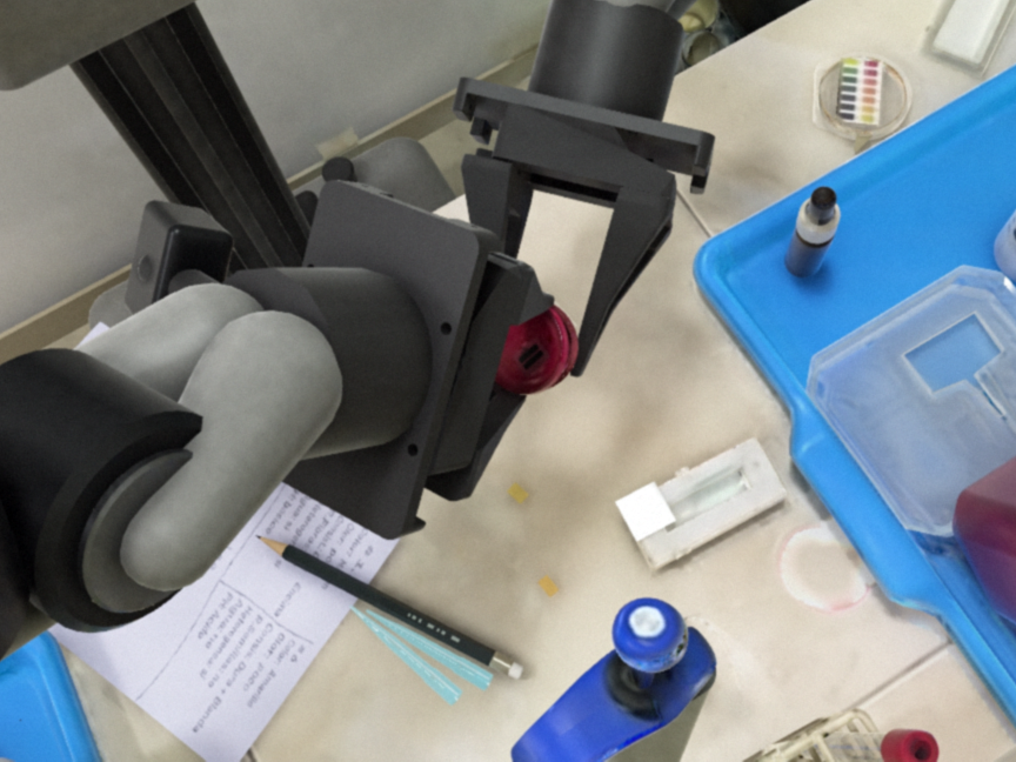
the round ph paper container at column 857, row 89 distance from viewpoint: 26 inches.
